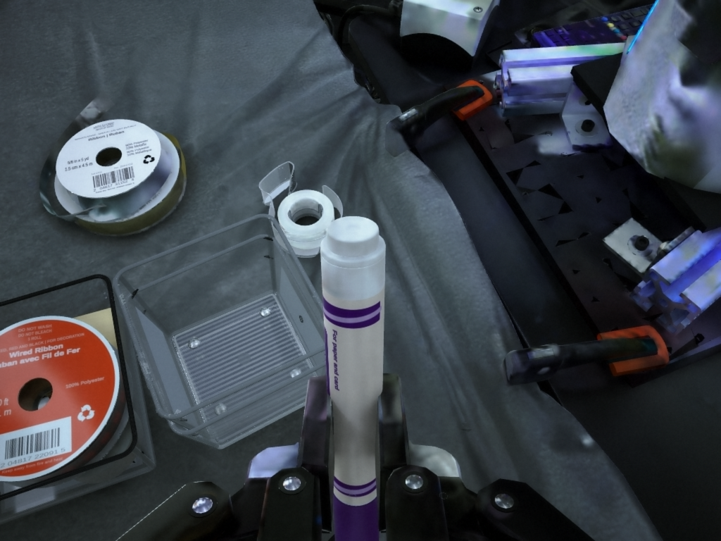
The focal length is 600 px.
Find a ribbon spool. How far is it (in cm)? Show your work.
Location: (110, 195)
Edges: (64, 219), (141, 123)
Size in the image = √((141 - 64)² + (219 - 123)²) = 123 px
True size ≈ 9.8 cm
Distance = focal length × true size / size in the image = 600 × 9.8 / 123 = 47.8 cm
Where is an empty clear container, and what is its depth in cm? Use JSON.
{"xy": [239, 309], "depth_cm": 41.4}
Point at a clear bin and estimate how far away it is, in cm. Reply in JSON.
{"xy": [289, 392], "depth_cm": 34.9}
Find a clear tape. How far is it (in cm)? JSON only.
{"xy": [281, 179], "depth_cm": 49.9}
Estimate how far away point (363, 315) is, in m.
0.141
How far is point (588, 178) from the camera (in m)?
0.484
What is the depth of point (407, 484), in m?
0.128
